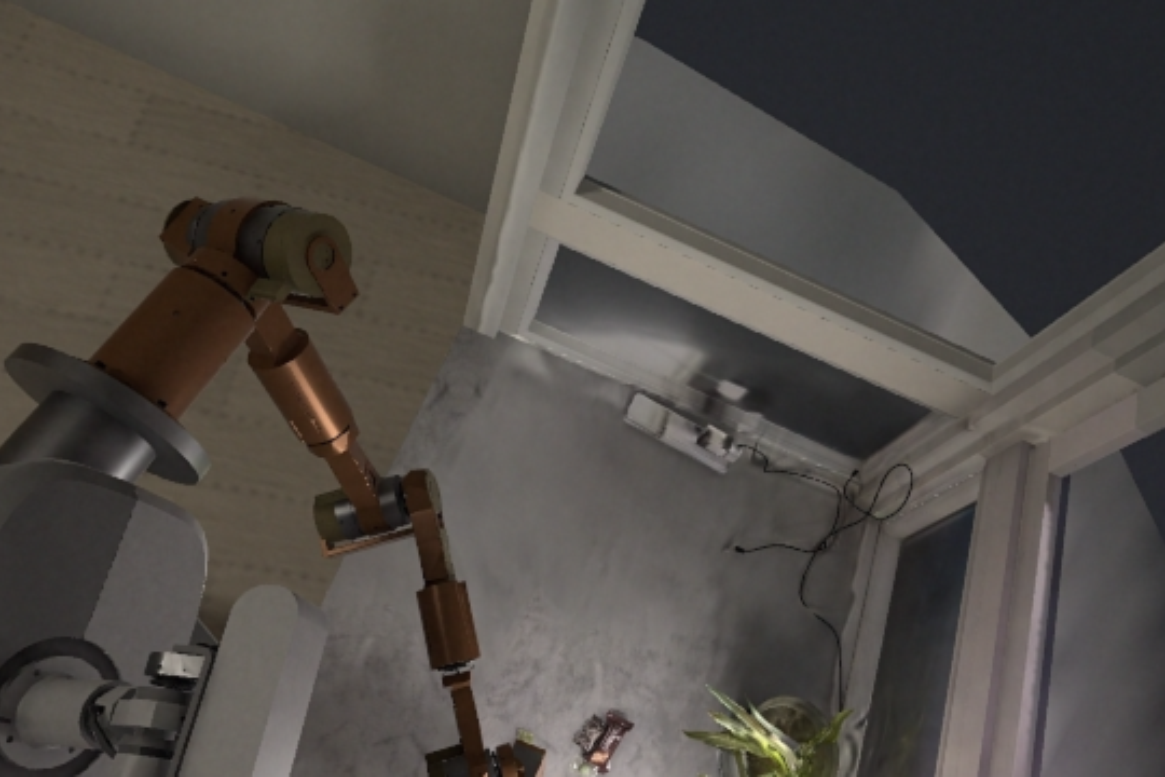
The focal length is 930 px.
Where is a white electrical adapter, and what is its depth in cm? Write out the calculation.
Location: (723, 450)
Endpoints: (630, 403), (735, 459)
Span in pixels = √((735 − 630)² + (459 − 403)²) = 119 px
Physical span ≈ 21.2 cm
Depth = focal length × physical span ÷ span in pixels = 930 × 21.2 ÷ 119 = 165.7 cm
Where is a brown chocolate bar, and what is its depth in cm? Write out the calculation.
Location: (613, 732)
Endpoints: (595, 765), (621, 718)
Span in pixels = √((621 − 595)² + (765 − 718)²) = 54 px
Physical span ≈ 7.7 cm
Depth = focal length × physical span ÷ span in pixels = 930 × 7.7 ÷ 54 = 132.6 cm
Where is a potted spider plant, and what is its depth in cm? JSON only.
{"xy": [745, 745], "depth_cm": 133.6}
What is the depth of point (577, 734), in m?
1.429
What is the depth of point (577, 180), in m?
1.263
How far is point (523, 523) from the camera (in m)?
1.539
